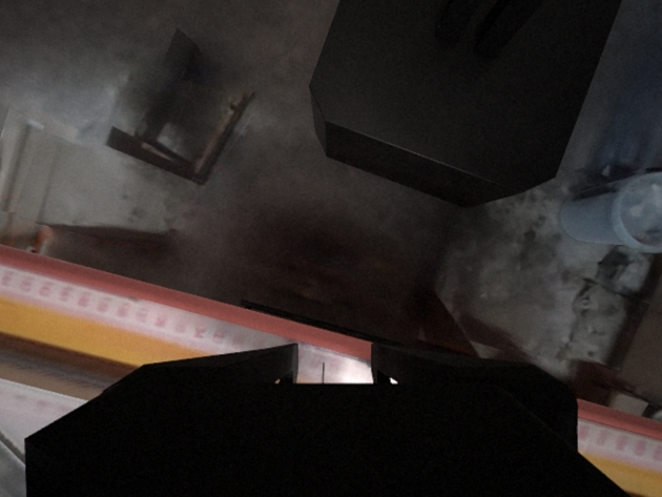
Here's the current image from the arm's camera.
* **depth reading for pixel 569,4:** 502 millimeters
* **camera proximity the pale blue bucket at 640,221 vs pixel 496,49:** pixel 496,49
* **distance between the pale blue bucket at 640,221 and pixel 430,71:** 745 millimeters
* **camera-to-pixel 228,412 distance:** 32 millimeters
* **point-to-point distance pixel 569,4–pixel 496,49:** 216 millimeters
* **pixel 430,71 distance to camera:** 503 millimeters
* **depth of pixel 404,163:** 569 millimeters
